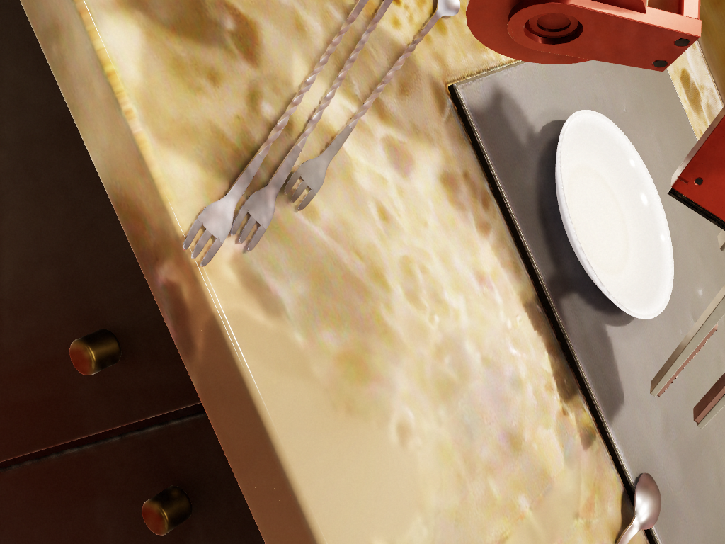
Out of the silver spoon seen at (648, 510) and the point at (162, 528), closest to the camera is the point at (162, 528).
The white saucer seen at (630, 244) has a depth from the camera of 65 cm.
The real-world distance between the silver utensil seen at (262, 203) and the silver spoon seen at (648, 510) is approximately 34 cm.
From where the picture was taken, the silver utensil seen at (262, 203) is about 40 cm away.
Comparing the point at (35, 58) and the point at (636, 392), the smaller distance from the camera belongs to the point at (35, 58).
